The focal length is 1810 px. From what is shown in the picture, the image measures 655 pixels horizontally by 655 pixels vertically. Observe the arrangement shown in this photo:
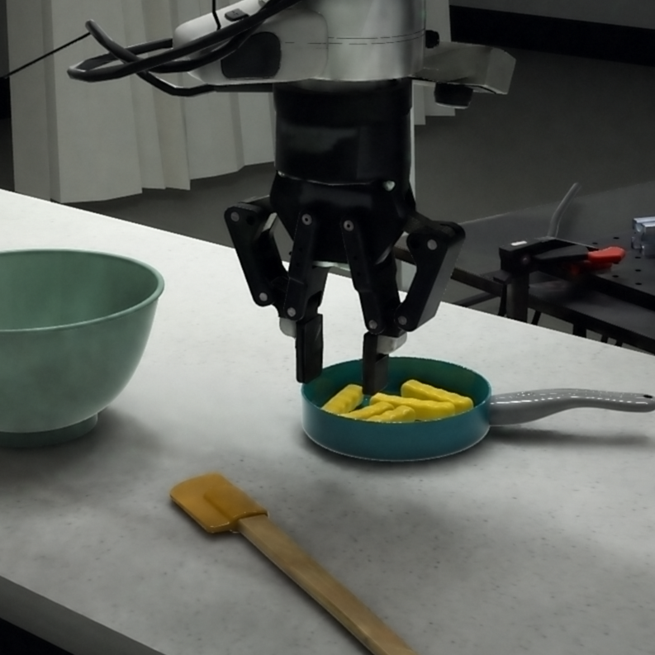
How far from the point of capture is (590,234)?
1.610 meters

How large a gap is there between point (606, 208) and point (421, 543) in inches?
31.94

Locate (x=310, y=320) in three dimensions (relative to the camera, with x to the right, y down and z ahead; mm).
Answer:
(-10, -4, 1014)

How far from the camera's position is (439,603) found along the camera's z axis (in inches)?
34.55

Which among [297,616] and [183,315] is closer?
[297,616]

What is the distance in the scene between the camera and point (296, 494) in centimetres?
100.2

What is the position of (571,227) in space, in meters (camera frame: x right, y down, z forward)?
(0.220, -0.090, 1.631)

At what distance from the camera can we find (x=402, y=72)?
931mm

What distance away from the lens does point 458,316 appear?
1296 millimetres

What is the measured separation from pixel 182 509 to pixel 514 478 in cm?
18.8

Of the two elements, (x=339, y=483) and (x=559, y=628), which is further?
(x=339, y=483)

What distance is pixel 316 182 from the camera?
0.976 metres

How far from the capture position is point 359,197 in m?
0.966

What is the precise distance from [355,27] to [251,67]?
0.184 ft

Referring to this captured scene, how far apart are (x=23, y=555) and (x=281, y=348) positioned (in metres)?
0.344

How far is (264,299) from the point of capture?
101.1 centimetres

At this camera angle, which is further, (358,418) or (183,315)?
(183,315)
